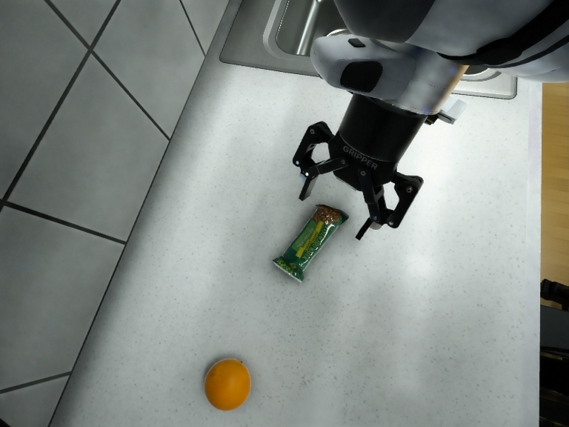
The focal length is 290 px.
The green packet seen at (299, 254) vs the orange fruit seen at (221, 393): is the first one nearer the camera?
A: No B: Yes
A
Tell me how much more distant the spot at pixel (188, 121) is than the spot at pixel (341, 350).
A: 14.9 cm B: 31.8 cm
A
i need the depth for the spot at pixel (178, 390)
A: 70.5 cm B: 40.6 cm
B
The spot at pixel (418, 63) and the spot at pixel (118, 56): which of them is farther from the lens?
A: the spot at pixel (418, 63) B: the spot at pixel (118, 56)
B
